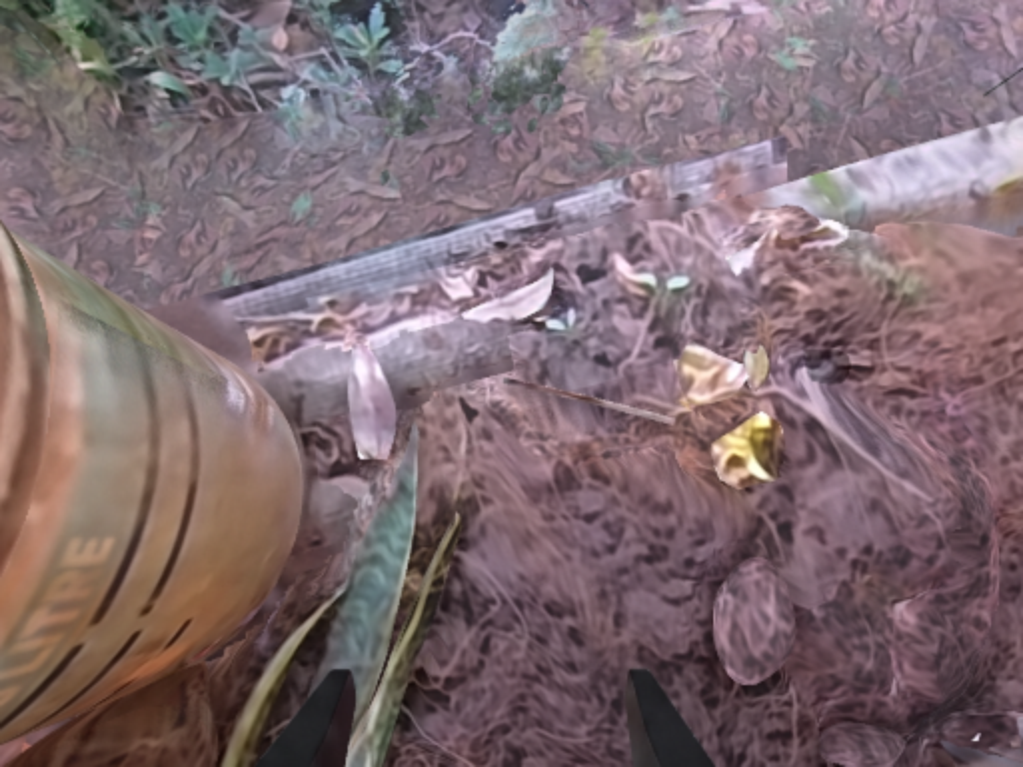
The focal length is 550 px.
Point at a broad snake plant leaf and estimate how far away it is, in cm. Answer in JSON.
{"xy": [368, 614], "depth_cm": 26.5}
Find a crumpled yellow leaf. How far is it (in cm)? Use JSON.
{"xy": [752, 466], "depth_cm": 25.8}
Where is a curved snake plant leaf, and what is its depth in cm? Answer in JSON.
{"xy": [244, 728], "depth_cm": 24.3}
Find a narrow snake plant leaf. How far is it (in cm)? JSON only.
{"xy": [404, 652], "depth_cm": 24.8}
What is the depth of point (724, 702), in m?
0.22
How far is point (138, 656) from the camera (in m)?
0.20
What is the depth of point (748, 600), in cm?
22.4
